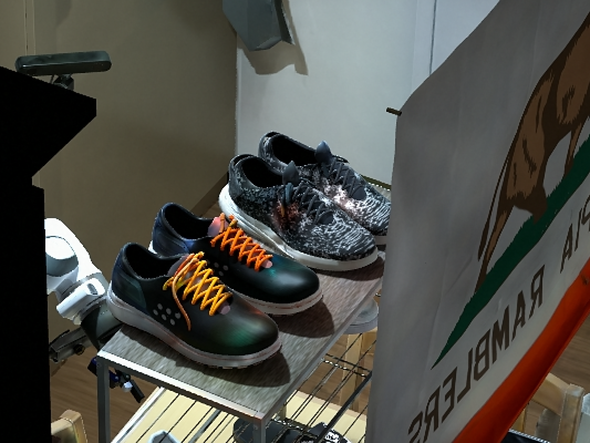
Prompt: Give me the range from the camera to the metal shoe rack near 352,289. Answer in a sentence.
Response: The depth is 14.5 feet.

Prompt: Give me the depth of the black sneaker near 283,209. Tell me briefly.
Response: Depth: 14.6 feet.

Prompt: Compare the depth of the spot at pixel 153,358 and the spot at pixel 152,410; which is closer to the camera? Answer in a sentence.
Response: I'd say the spot at pixel 153,358.

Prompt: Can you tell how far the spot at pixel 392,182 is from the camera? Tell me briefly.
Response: Looks like 10.7 feet.

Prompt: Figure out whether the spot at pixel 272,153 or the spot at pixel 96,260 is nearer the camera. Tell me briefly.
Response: Should be the spot at pixel 272,153.

